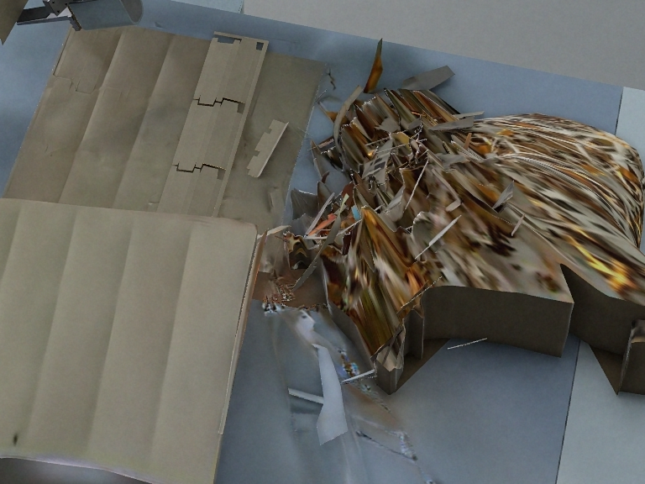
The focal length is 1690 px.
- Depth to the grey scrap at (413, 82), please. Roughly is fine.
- ~9 ft
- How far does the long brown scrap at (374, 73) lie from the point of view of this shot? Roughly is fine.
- ~9 ft
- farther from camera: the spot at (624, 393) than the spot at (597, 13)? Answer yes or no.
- no
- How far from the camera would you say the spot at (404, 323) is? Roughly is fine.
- ~8 ft
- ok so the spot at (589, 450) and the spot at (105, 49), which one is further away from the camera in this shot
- the spot at (105, 49)
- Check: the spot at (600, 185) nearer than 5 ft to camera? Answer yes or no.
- no
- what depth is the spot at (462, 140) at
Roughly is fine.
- ~8 ft
